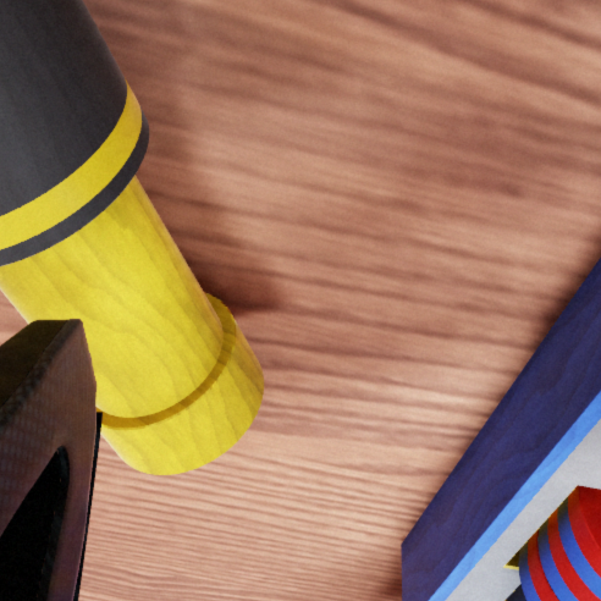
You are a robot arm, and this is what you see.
front-most of the spot at [271, 198], the spot at [338, 507]: The spot at [271, 198].
straight-line distance the spot at [271, 198] to the spot at [489, 362]: 66 mm.
the spot at [489, 362] range from camera: 201 mm.
camera distance the spot at [194, 225] minus the spot at [76, 378]: 73 mm.
